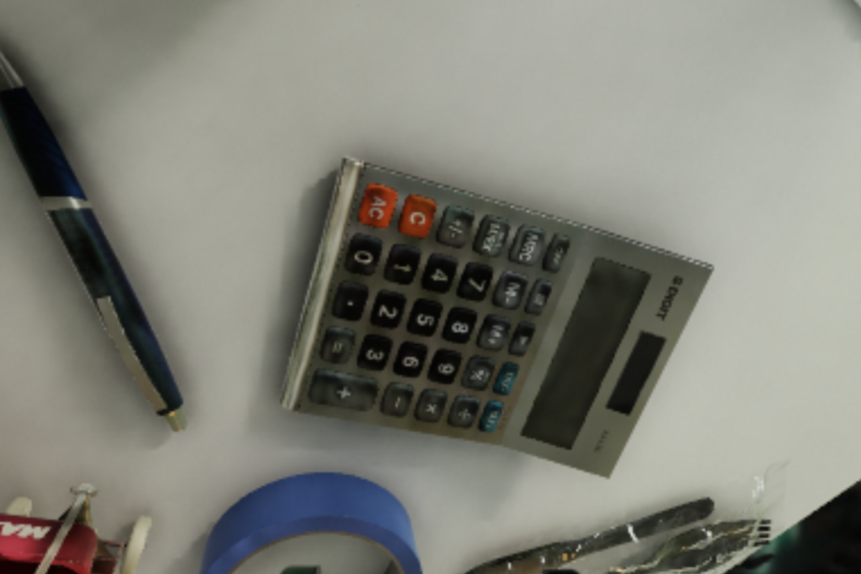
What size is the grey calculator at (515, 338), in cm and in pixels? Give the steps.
True span ~ 14.0 cm
Endpoints: (309, 280), (657, 379)
Span in the image = sqrt((657 - 309)**2 + (379 - 280)**2) = 362 px
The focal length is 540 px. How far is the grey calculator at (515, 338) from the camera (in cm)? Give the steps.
Depth = focal length * true span / span in the image = 540 * 14.0 / 362 = 20.9 cm
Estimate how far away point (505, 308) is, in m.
0.200
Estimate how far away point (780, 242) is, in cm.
23.5
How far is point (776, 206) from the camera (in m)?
0.228
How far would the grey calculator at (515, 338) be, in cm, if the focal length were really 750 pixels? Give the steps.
Depth = focal length * true span / span in the image = 750 * 14.0 / 362 = 29.0 cm
